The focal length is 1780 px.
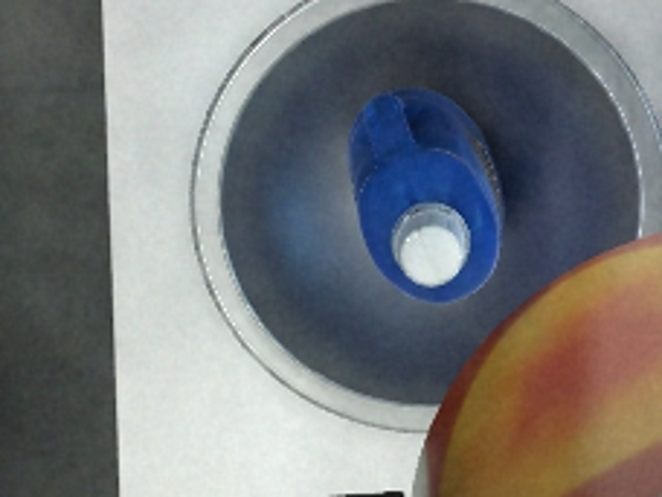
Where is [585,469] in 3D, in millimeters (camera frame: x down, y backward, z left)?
(16, -129, -19)

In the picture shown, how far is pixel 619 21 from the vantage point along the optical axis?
597 millimetres

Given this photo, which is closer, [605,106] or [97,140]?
[605,106]

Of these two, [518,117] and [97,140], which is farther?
[97,140]

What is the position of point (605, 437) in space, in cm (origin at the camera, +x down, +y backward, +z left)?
(1.4, -13.1, -2.0)

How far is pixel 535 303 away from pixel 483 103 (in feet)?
1.657

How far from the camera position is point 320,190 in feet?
2.209

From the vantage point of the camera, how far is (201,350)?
0.635m

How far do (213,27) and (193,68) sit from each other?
16 millimetres

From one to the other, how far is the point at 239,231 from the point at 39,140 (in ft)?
1.530

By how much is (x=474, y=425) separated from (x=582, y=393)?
17 millimetres

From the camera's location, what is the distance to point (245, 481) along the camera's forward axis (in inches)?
25.47

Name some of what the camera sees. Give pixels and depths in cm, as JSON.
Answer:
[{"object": "blue detergent bottle", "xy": [439, 146], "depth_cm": 59.5}]

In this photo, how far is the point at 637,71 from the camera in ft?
1.973

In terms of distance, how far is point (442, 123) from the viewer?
0.612 meters

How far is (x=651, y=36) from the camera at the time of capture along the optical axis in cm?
59.8

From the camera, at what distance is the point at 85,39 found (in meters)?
1.063

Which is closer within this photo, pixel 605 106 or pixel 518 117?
pixel 605 106
